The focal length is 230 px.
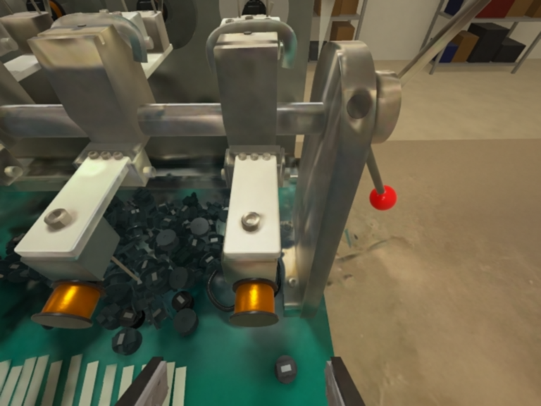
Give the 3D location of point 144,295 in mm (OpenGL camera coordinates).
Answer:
(-184, -135, -337)

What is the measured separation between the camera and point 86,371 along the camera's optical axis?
0.301 metres

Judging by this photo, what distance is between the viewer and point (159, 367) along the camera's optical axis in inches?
3.63

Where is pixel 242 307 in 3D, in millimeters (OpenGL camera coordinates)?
(-15, -57, -126)

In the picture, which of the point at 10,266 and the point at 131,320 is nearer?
the point at 131,320

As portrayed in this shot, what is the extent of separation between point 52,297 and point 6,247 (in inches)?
16.36

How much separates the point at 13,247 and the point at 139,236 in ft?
0.731

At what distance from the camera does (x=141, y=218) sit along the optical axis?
42.0 centimetres

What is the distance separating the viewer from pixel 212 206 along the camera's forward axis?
45.6cm

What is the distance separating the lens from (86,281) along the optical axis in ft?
0.443

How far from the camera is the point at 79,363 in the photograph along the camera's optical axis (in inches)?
12.08

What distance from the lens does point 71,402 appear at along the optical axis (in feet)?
0.925

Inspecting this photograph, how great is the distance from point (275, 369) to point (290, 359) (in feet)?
0.071

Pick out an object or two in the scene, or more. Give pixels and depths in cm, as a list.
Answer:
- orange copper coil (254,299): 12.7 cm
- black spool (282,366): 28.7 cm

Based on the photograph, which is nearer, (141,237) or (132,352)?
(132,352)

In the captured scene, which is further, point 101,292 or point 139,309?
point 139,309

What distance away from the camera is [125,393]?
0.262 ft

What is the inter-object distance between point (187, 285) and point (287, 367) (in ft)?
0.579
